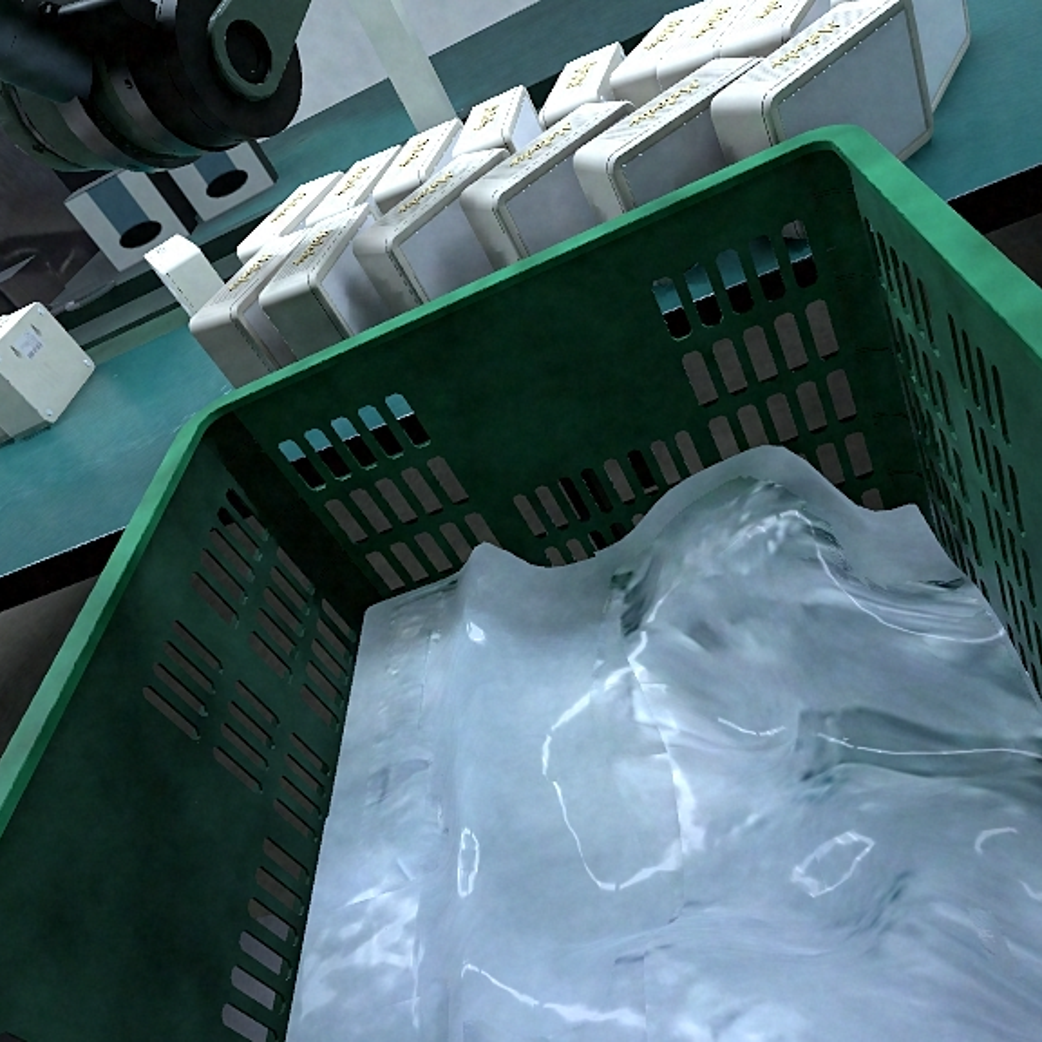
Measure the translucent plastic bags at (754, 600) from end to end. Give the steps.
Actual size ≈ 25.0 cm
Endpoints: (622, 641), (938, 544)
Size in the image = √((938 − 622)² + (641 − 544)²) = 331 px
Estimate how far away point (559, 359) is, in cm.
61.9
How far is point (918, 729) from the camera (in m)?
0.55
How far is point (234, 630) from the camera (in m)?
0.58
